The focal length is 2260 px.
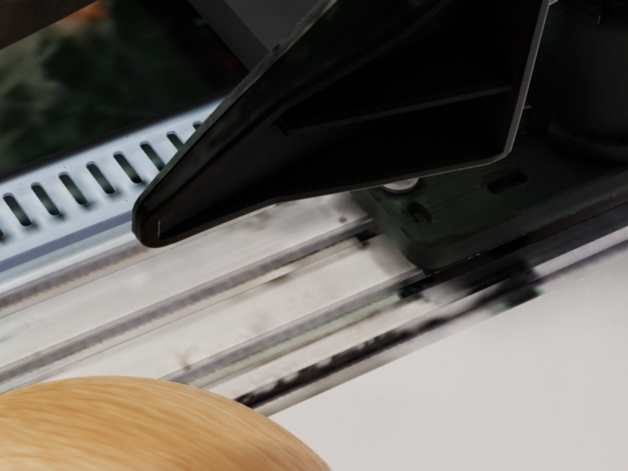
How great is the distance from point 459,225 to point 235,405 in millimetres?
297

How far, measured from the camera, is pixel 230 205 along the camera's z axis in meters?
0.45

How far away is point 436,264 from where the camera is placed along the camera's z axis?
0.77 metres

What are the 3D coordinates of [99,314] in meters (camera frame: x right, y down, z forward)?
(-0.073, 0.027, 0.768)

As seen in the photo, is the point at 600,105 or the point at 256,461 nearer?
the point at 256,461

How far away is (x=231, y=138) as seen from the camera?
16.89 inches

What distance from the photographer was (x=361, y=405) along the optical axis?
0.74 m

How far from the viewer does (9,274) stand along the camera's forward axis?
0.78m

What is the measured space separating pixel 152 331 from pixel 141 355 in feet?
0.04

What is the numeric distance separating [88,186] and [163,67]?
79mm

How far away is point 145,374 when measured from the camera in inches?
29.53

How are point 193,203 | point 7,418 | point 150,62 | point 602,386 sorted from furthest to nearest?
point 150,62, point 602,386, point 7,418, point 193,203

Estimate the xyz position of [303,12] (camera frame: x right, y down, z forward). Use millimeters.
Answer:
(-4, -84, 852)

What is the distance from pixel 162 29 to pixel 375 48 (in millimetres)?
470

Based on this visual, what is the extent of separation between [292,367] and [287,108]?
33.4 cm

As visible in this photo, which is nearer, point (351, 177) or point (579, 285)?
point (351, 177)

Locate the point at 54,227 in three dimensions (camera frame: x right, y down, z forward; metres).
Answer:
(-0.091, -0.003, 0.793)

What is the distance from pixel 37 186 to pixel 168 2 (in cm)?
11.3

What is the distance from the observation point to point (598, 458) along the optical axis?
0.73m

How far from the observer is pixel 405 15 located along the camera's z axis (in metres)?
0.42

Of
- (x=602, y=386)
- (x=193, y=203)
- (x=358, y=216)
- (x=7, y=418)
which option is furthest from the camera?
(x=358, y=216)

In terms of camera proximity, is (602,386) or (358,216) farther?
(358,216)

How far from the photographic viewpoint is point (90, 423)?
468 millimetres
